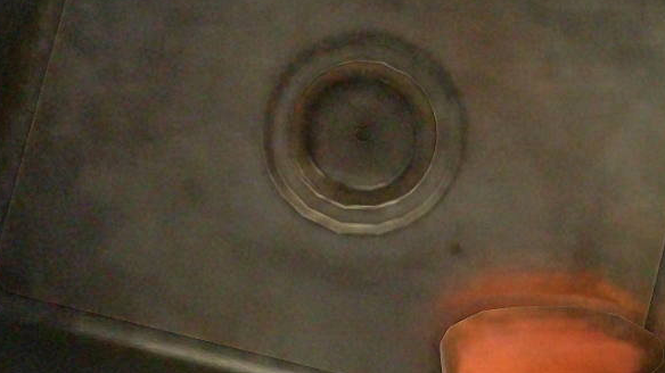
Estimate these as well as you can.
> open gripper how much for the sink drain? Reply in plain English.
A gripper closing on the sink drain needs an opening of about 0.085 metres.
